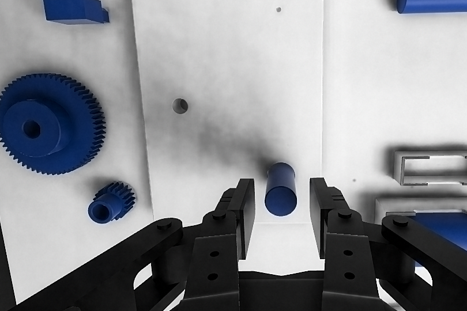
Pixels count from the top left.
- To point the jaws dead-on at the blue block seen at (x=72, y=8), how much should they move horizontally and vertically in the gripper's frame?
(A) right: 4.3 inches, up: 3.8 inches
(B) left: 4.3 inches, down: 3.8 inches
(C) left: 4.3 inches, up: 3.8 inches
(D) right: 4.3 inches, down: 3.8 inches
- C
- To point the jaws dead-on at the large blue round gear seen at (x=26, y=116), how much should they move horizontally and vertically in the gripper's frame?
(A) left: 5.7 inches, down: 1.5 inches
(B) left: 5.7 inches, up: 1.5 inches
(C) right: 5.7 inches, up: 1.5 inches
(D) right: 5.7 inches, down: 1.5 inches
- B
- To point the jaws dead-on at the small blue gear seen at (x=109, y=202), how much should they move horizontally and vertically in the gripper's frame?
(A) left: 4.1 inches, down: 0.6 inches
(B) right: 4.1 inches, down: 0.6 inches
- A
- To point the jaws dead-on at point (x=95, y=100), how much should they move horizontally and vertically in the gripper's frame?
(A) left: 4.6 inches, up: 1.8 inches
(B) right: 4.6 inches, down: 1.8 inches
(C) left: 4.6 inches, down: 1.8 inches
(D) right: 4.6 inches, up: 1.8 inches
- A
